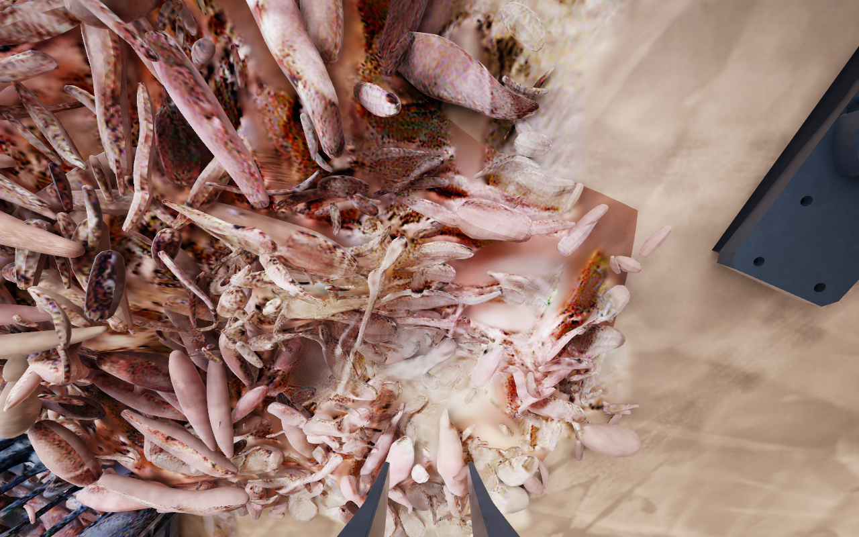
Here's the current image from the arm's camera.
Question: If you want to line up with the root at (449, 468), is it a left or a right move?
Answer: Right.

Question: What forward advance puts the fingertips level with the spot at pixel (749, 395)? A rough figure will do. Spell it out.
Answer: Five centimetres.

Question: Quick one: lateral offset from the jaws to the spot at pixel (570, 158)? A rough figure will do. Spell it out.
Answer: Ten centimetres to the right.

Question: Does aligning the hand with the spot at pixel (395, 205) involve moving right? Write 1 for yes and 0 for no.
Answer: 0

